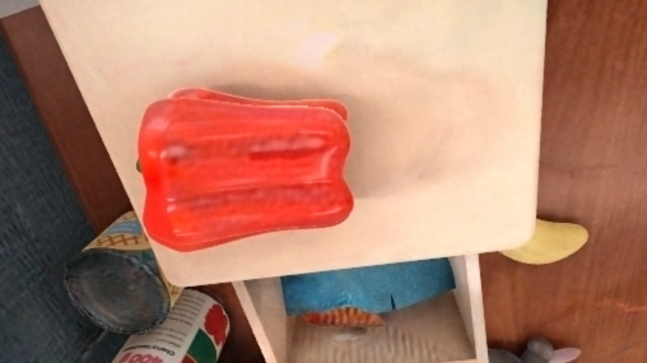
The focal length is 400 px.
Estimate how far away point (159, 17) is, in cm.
12.4
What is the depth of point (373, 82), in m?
0.128
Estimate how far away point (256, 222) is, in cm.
10.9
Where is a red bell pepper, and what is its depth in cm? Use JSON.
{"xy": [187, 166], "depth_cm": 10.0}
